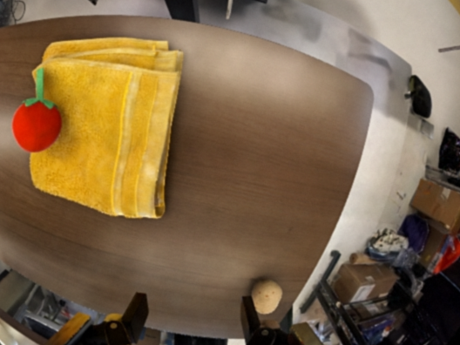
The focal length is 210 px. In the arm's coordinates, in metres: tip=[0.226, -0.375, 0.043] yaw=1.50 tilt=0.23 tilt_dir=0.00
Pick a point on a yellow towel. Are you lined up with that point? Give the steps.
Yellow towel: pixel (91, 98)
Going straight down, the gripper lands at: (198, 236)
Offset right in the image ~ -0.100 m
Offset up in the image ~ 0.156 m
Image right, in the arm's axes = (cos(yaw), sin(yaw)) = (cos(1.50), sin(1.50)) = (0.071, 0.997)
Image up, in the arm's axes = (-sin(yaw), cos(yaw)) = (-0.997, 0.071)
Move = offset right * image right + offset up * image up = -0.100 * (0.071, 0.997) + 0.156 * (-0.997, 0.071) = (-0.163, -0.089) m
Target = tip + move = (0.226, -0.375) + (-0.163, -0.089) = (0.063, -0.464) m
Distance to move = sqrt((-0.163)**2 + (-0.089)**2) = 0.186 m
Lined up (within 0.02 m)? 0.186 >= 0.02, so no
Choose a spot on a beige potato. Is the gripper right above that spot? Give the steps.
Beige potato: pixel (264, 301)
Going straight down, the gripper lands at: (198, 236)
Offset right in the image ~ 0.082 m
Offset up in the image ~ -0.086 m
Image right, in the arm's axes = (cos(yaw), sin(yaw)) = (cos(1.50), sin(1.50)) = (0.071, 0.997)
Image up, in the arm's axes = (-sin(yaw), cos(yaw)) = (-0.997, 0.071)
Move = offset right * image right + offset up * image up = 0.082 * (0.071, 0.997) + (-0.086) * (-0.997, 0.071) = (0.092, 0.076) m
Target = tip + move = (0.226, -0.375) + (0.092, 0.076) = (0.318, -0.299) m
Distance to move = sqrt(0.092**2 + 0.076**2) = 0.119 m
Lined up (within 0.02 m)? 0.119 >= 0.02, so no
